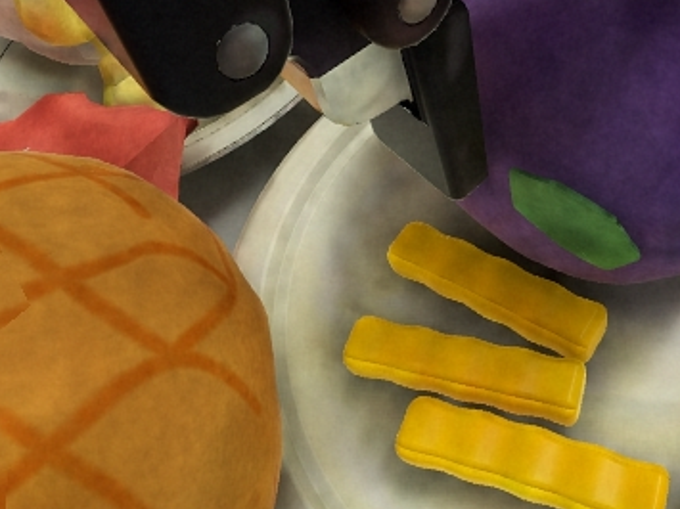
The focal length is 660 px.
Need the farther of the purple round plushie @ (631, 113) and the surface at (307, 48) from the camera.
the purple round plushie @ (631, 113)
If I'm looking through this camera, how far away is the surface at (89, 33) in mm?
199 mm
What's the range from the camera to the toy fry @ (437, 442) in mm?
132 mm
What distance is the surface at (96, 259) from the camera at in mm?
94 mm
